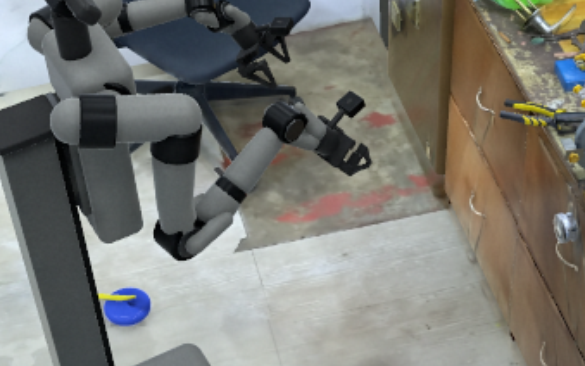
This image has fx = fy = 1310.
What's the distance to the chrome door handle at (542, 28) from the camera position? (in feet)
10.1 ft
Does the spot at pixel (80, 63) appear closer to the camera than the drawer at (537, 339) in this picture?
yep
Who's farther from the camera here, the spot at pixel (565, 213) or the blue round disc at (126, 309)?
the blue round disc at (126, 309)
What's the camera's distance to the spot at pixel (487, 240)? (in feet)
11.4 ft
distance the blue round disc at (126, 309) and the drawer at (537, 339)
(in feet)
3.7 ft
